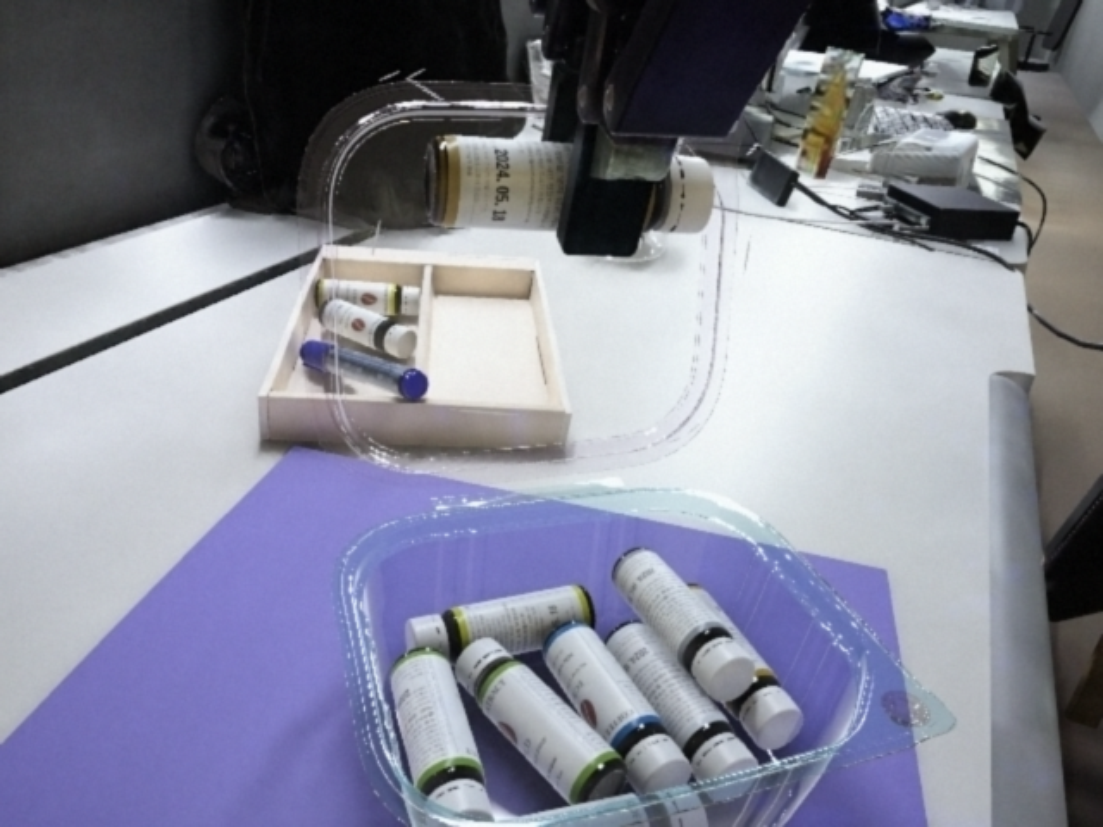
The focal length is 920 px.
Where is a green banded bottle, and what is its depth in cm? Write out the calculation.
Location: (502, 700)
Opposite edges: (527, 757), (573, 711)
Span in the image = √((573 - 527)² + (757 - 711)²) = 65 px
True span ≈ 2.3 cm
Distance from the camera = focal length × true span / span in the image = 920 × 2.3 / 65 = 32.6 cm
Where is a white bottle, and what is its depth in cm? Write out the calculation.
Location: (478, 173)
Opposite edges: (494, 228), (500, 138)
Span in the image = √((500 - 494)² + (228 - 138)²) = 90 px
True span ≈ 2.3 cm
Distance from the camera = focal length × true span / span in the image = 920 × 2.3 / 90 = 23.5 cm
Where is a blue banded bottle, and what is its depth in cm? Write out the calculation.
Location: (619, 696)
Opposite edges: (576, 709), (625, 672)
Span in the image = √((625 - 576)² + (709 - 672)²) = 61 px
True span ≈ 2.3 cm
Distance from the camera = focal length × true span / span in the image = 920 × 2.3 / 61 = 34.7 cm
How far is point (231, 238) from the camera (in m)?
0.848
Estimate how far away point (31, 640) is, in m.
0.379
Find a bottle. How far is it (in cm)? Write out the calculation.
Location: (654, 605)
Opposite edges: (647, 625), (688, 587)
Span in the image = √((688 - 647)² + (625 - 587)²) = 56 px
True span ≈ 2.3 cm
Distance from the camera = focal length × true span / span in the image = 920 × 2.3 / 56 = 37.8 cm
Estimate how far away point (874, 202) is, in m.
1.220
